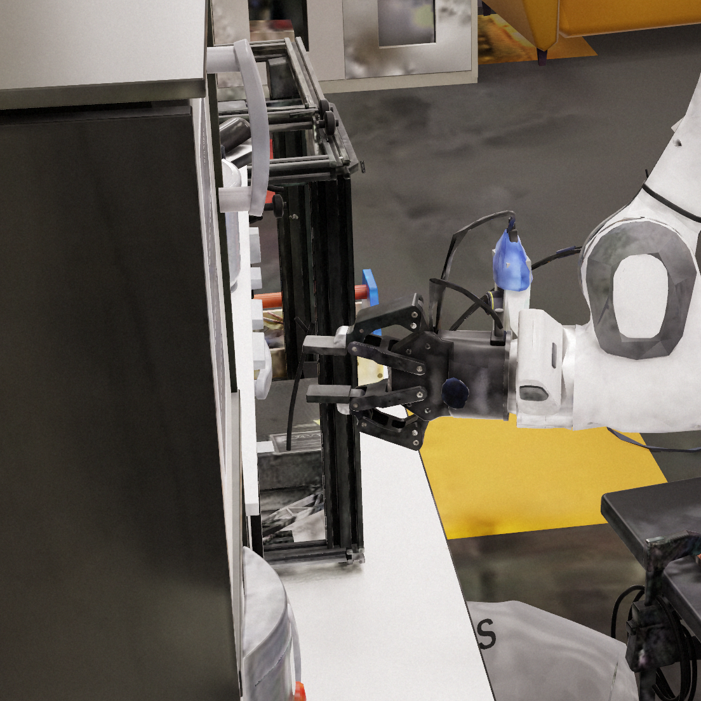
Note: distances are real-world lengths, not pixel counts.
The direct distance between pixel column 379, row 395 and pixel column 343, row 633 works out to 0.434 m.
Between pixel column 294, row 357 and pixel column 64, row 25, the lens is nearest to pixel column 64, row 25.
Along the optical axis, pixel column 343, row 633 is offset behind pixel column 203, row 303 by 1.163 m.
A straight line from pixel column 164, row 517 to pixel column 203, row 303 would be 0.101 m long.
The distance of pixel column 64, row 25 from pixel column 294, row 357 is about 1.567 m.
